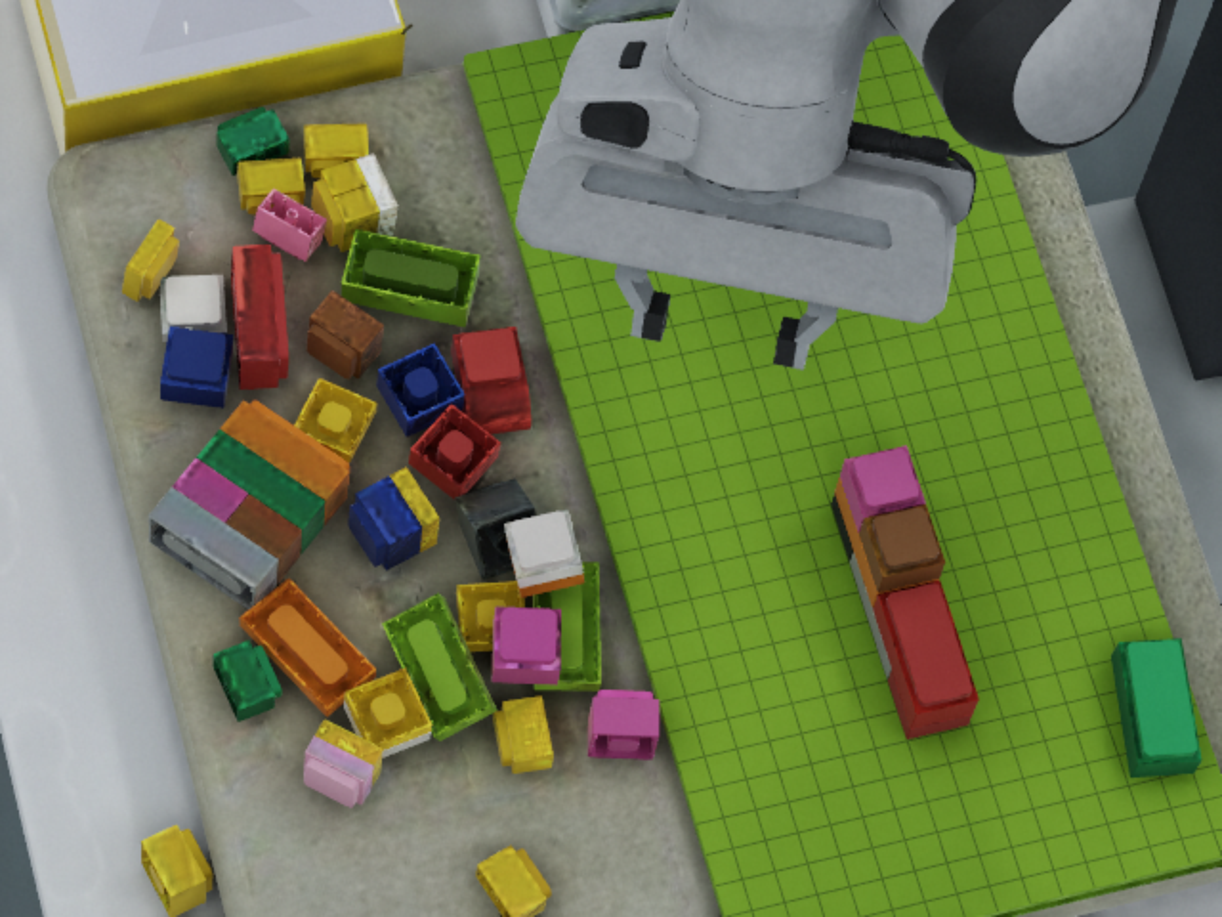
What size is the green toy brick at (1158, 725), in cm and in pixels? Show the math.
Actual size ~ 6.6 cm
Opposite edges: (1145, 640), (1167, 775)
Apparent size = sqrt((1167 - 1145)**2 + (775 - 640)**2) = 137 px
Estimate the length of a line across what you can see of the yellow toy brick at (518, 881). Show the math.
Actual size ~ 2.6 cm
Opposite edges: (492, 899), (537, 869)
Apparent size = sqrt((537 - 492)**2 + (899 - 869)**2) = 54 px
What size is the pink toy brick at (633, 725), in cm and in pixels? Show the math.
Actual size ~ 3.4 cm
Opposite edges: (588, 725), (658, 725)
Apparent size = 658 - 588 = 70 px
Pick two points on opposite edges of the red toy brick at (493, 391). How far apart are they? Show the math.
Actual size ~ 5.2 cm
Opposite edges: (481, 330), (502, 433)
Apparent size = sqrt((502 - 481)**2 + (433 - 330)**2) = 105 px
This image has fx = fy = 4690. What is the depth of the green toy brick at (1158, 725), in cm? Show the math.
Distance from the camera = focal length * actual size / apparent size = 4690 * 6.6 / 137 = 225.9 cm
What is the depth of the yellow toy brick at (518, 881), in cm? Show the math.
Distance from the camera = focal length * actual size / apparent size = 4690 * 2.6 / 54 = 225.8 cm
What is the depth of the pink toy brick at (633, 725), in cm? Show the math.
Distance from the camera = focal length * actual size / apparent size = 4690 * 3.4 / 70 = 227.8 cm
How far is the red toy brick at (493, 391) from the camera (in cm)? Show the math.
Distance from the camera = focal length * actual size / apparent size = 4690 * 5.2 / 105 = 232.3 cm
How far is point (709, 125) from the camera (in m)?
2.072
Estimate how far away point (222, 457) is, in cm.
226.5
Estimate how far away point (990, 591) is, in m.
2.295
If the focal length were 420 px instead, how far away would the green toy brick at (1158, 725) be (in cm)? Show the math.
Distance from the camera = focal length * actual size / apparent size = 420 * 6.6 / 137 = 20.2 cm
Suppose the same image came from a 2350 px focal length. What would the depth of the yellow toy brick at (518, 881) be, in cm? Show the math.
Distance from the camera = focal length * actual size / apparent size = 2350 * 2.6 / 54 = 113.1 cm
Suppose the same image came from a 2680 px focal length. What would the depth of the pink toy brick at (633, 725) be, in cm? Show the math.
Distance from the camera = focal length * actual size / apparent size = 2680 * 3.4 / 70 = 130.2 cm
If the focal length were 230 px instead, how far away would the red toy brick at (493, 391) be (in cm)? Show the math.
Distance from the camera = focal length * actual size / apparent size = 230 * 5.2 / 105 = 11.4 cm
